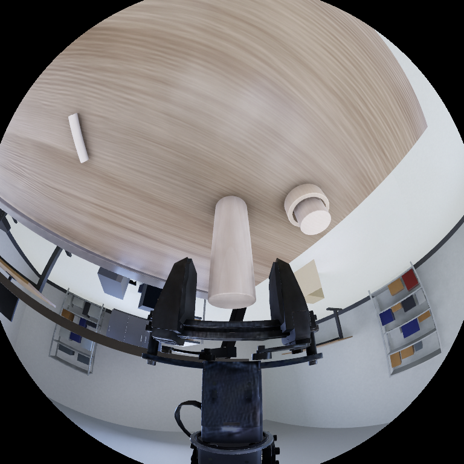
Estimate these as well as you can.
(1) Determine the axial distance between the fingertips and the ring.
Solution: 52 millimetres
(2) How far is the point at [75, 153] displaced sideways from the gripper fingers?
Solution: 153 millimetres left
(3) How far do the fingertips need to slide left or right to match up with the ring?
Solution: 67 millimetres right
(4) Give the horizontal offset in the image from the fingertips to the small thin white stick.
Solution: 132 millimetres left
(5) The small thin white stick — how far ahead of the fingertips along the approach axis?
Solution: 59 millimetres
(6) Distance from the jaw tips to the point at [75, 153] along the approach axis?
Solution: 66 millimetres
